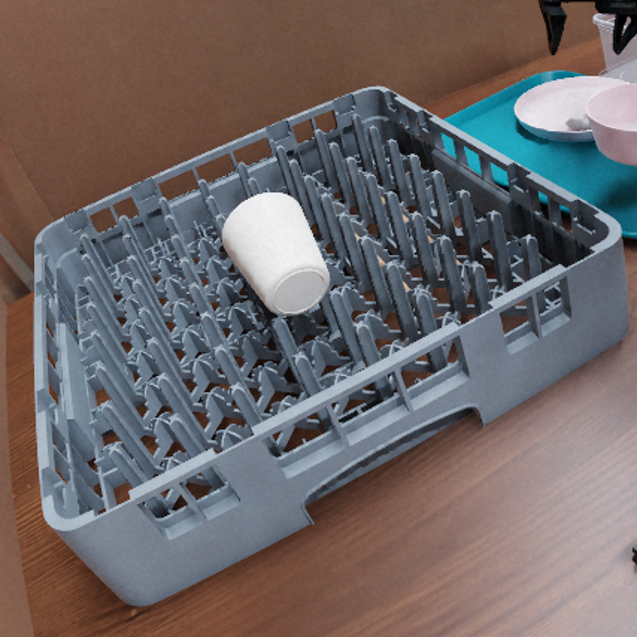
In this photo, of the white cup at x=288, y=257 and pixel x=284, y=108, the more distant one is pixel x=284, y=108.
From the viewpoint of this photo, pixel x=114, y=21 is 0.780 meters away.
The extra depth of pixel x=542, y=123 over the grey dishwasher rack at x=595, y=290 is 0.356 meters.
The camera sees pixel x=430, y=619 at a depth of 0.413 meters.
